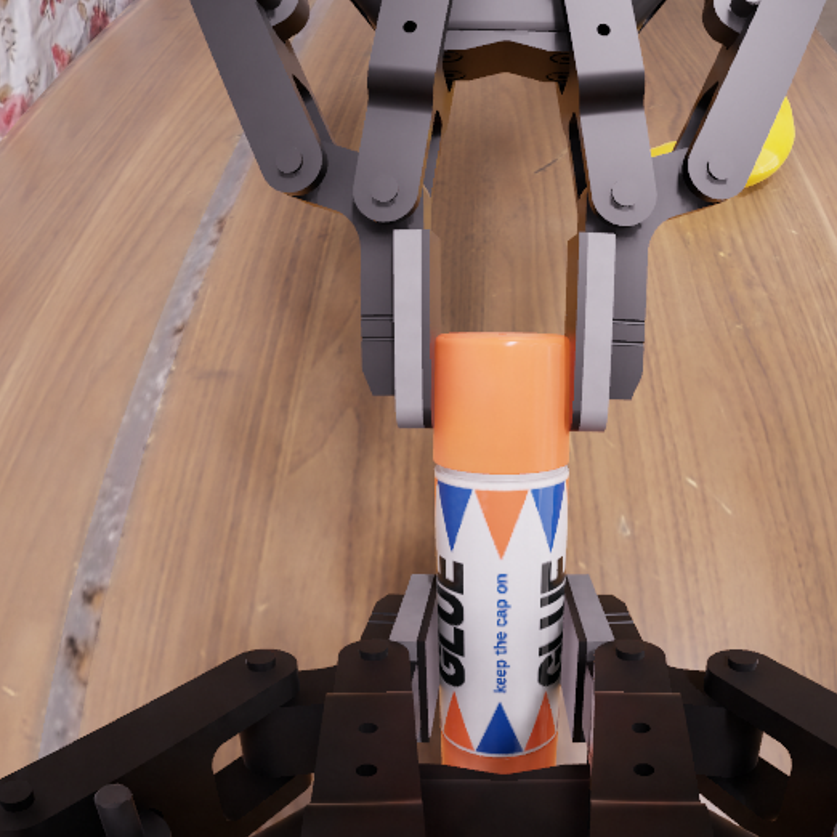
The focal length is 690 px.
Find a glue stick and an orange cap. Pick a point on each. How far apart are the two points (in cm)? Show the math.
Glue stick: pixel (521, 648), depth ≈ 13.2 cm
Orange cap: pixel (475, 392), depth ≈ 12.4 cm
Gap in the image plane ≈ 5.1 cm
Depth gap = 13.2 - 12.4 = 0.8 cm
Distance = √(gap in the image plane² + depth gap²) = √(5.1² + 0.8²) = 5.2 cm
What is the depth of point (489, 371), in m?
0.122
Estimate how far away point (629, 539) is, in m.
0.257
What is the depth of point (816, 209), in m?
0.371
